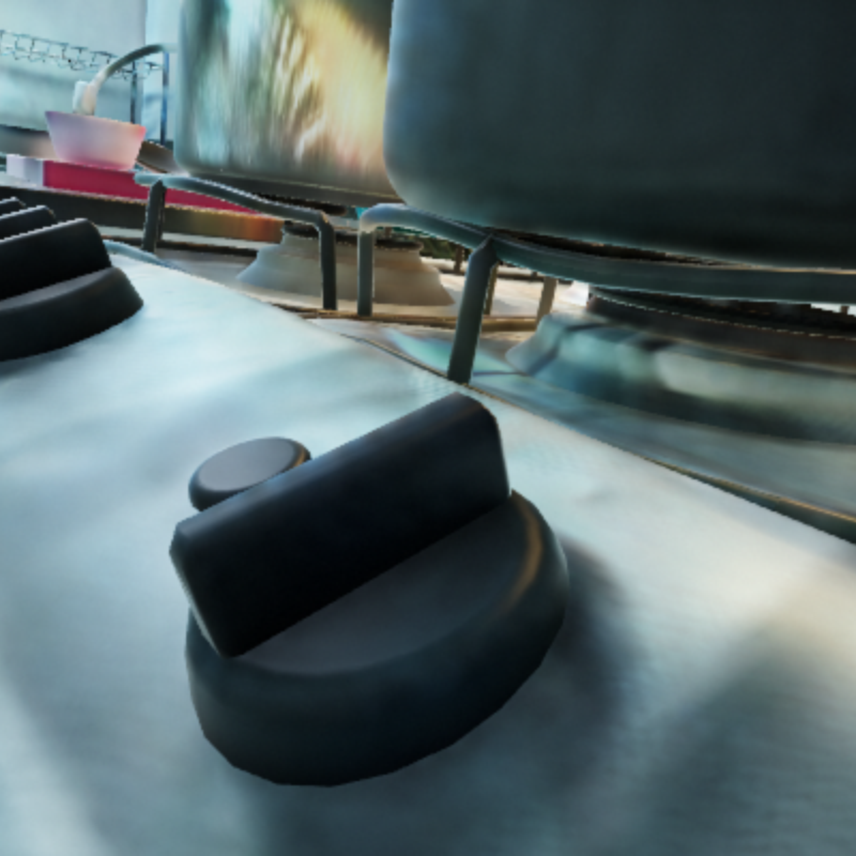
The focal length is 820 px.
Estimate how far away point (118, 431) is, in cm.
16.2
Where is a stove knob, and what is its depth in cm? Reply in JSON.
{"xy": [435, 615], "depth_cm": 8.7}
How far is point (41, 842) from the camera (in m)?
0.09
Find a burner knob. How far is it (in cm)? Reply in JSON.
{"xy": [54, 283], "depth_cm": 22.5}
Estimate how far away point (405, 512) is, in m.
0.09
